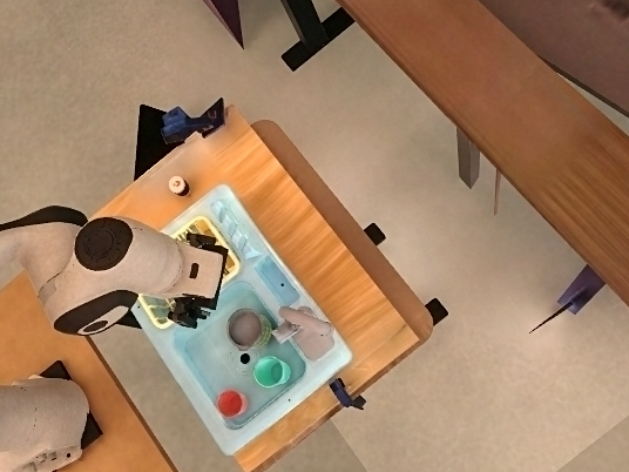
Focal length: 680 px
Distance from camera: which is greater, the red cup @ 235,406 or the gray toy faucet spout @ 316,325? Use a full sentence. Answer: In terms of distance to the camera, between the red cup @ 235,406 and the gray toy faucet spout @ 316,325 the larger belongs to the red cup.
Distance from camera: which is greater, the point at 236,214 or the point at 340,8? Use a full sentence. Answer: In terms of distance to the camera, between the point at 236,214 and the point at 340,8 the larger belongs to the point at 340,8.
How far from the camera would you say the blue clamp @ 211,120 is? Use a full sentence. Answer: From where the picture was taken, the blue clamp @ 211,120 is about 1326 millimeters away.
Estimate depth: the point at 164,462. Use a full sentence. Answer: The point at 164,462 is at a depth of 1251 millimeters.
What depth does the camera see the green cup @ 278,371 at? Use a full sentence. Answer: The z-distance from the camera to the green cup @ 278,371 is 1178 millimeters.
